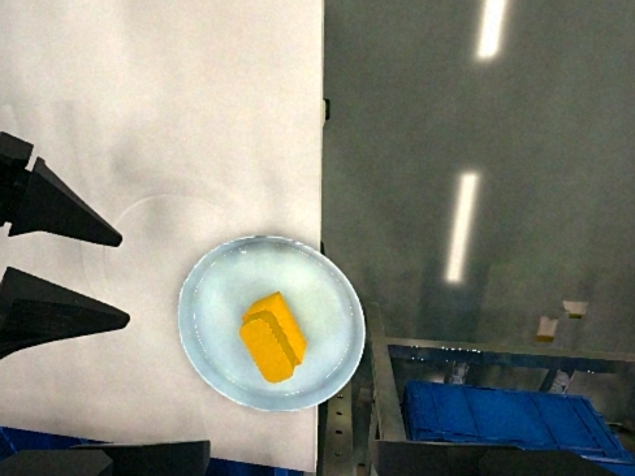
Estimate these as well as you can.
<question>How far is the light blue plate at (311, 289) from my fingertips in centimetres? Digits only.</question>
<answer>15.8</answer>
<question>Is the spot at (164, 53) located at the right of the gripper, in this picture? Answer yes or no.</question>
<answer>no</answer>
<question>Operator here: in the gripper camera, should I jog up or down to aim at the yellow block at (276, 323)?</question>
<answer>up</answer>
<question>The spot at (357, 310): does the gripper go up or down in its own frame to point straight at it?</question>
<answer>up</answer>
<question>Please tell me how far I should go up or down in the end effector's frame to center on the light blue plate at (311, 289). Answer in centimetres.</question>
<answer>up: 9.3</answer>
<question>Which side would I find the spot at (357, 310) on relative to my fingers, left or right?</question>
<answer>right</answer>
